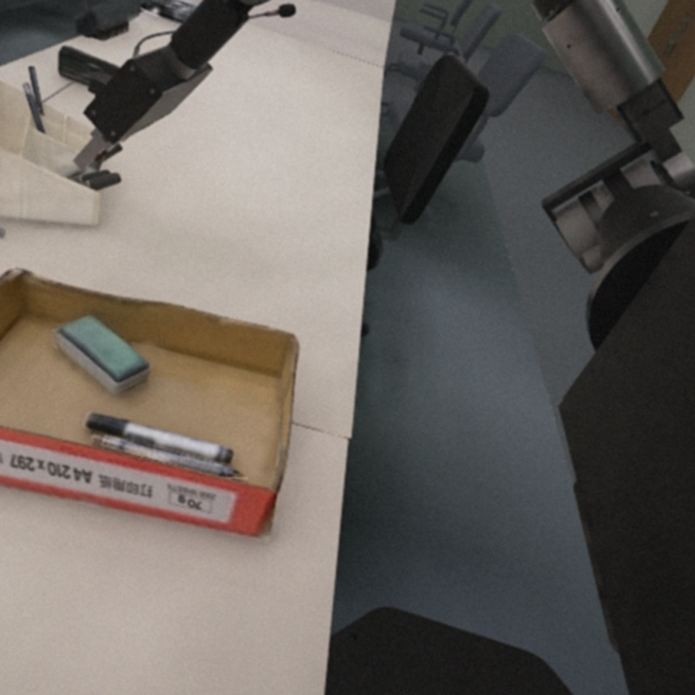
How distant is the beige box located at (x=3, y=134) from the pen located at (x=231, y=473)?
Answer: ~737 millimeters
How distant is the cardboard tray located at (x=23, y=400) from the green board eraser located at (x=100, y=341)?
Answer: ~95 millimeters
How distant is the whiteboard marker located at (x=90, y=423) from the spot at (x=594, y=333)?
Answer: ~507 millimeters
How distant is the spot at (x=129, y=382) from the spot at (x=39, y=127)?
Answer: ~506 millimeters
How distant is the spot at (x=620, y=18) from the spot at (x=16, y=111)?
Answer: ~886 millimeters
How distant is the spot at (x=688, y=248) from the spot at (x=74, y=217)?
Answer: ~776 millimeters
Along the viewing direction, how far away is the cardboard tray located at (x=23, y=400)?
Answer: ~590 millimeters
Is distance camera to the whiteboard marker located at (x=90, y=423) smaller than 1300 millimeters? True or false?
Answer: True
